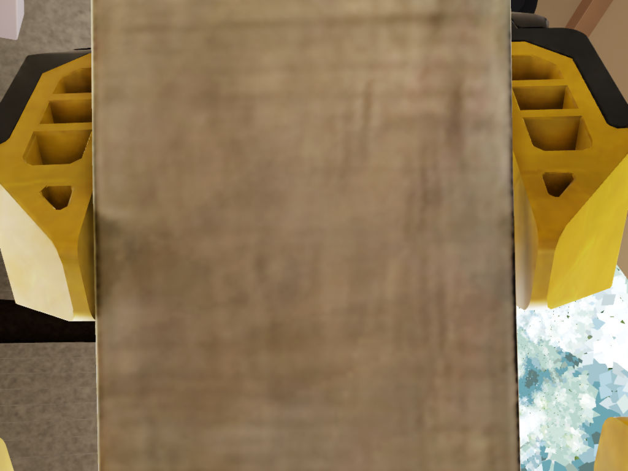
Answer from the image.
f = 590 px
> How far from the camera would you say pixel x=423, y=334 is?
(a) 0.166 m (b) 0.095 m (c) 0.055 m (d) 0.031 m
(b) 0.095 m
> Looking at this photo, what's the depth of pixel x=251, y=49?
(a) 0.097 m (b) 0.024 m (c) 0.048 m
(a) 0.097 m
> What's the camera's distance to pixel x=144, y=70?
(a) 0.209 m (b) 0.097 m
(b) 0.097 m
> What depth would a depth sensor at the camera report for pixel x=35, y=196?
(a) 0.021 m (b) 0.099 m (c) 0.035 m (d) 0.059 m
(b) 0.099 m
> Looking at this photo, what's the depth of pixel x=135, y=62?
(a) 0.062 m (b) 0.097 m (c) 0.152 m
(b) 0.097 m
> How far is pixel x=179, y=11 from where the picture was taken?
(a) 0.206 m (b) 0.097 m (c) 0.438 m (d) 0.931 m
(b) 0.097 m
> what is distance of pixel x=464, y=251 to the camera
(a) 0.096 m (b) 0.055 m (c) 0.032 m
(a) 0.096 m
